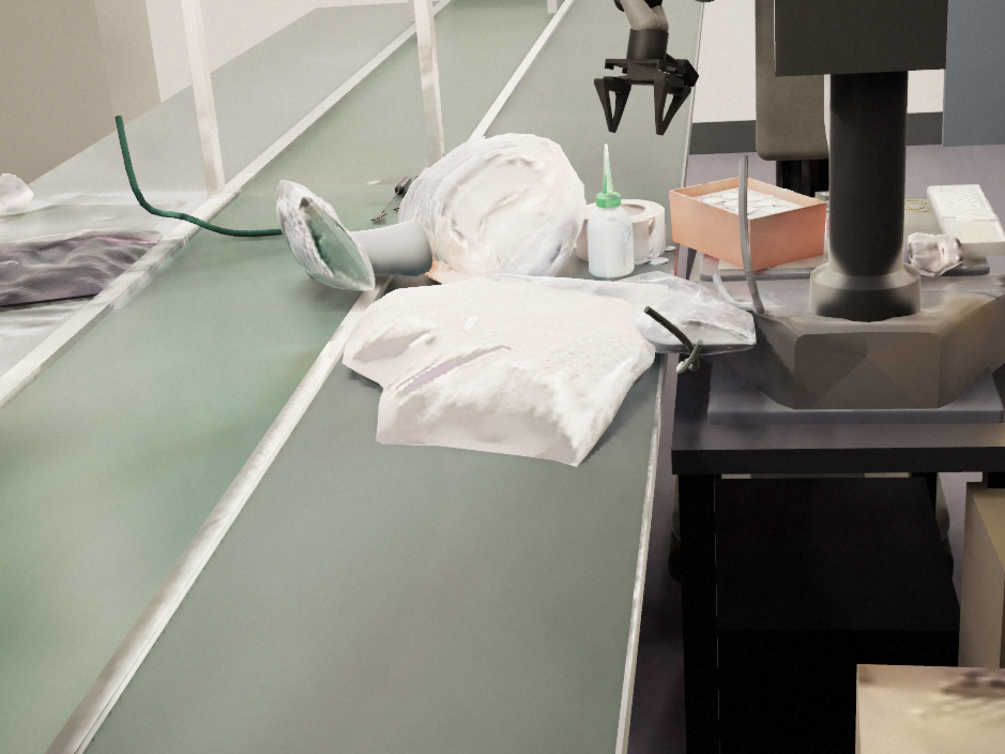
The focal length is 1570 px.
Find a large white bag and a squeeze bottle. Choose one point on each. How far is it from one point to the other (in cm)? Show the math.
Large white bag: at (443, 215), depth ≈ 211.0 cm
Squeeze bottle: at (612, 234), depth ≈ 213.0 cm
Offset across the image ≈ 22.9 cm
Depth offset = 213.0 - 211.0 = 2.0 cm
Distance = √(offset across the image² + depth offset²) = √(22.9² + 2.0²) = 23.0 cm
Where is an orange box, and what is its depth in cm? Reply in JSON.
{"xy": [787, 228], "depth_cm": 202.8}
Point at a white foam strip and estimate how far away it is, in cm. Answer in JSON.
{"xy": [958, 204], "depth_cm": 217.9}
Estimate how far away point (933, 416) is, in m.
1.77
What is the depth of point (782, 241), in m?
2.03
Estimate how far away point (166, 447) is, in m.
1.72
